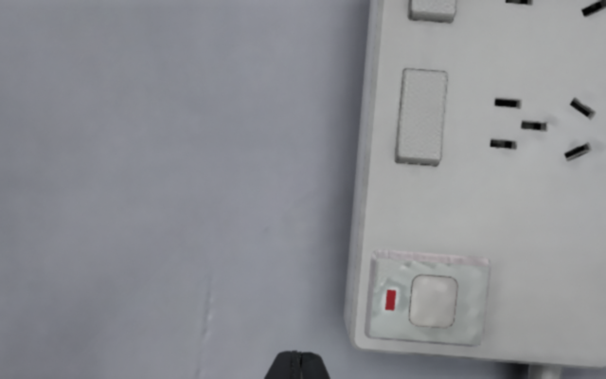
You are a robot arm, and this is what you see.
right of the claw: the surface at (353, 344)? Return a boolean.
True

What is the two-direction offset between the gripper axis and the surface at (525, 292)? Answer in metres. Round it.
The in-plane displacement from the gripper axis to the surface at (525, 292) amounts to 0.07 metres to the right and 0.04 metres down.

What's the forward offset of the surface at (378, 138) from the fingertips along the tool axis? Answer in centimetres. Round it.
Along the gripper's pointing direction, the surface at (378, 138) lies ahead of the fingertips by 10 centimetres.

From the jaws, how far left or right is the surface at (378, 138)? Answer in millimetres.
Laterally, the surface at (378, 138) lies away from the gripper tips by 25 millimetres to the right.

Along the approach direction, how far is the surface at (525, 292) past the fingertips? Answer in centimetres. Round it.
Only counting the approach direction, the surface at (525, 292) is forward of the fingertip plane by 8 centimetres.

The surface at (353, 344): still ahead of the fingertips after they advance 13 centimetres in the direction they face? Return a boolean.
False

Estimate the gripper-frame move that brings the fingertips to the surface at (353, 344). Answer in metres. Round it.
In the end effector's own frame, reaching the surface at (353, 344) takes a move of 0.02 metres to the right, 0.06 metres down and 0.07 metres forward.

